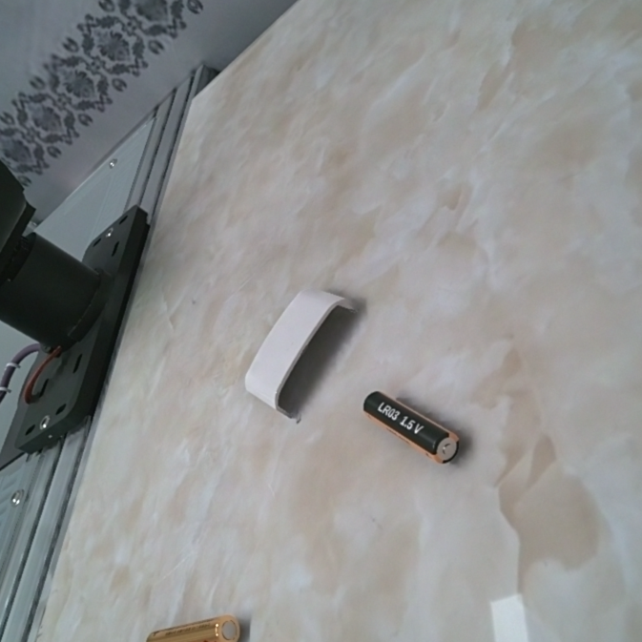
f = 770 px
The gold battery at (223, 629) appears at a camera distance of 265 mm.
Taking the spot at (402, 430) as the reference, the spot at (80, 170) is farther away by 600 mm.
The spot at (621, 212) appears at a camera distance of 245 mm.
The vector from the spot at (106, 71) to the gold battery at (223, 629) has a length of 632 mm.
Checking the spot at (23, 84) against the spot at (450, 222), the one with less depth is the spot at (450, 222).
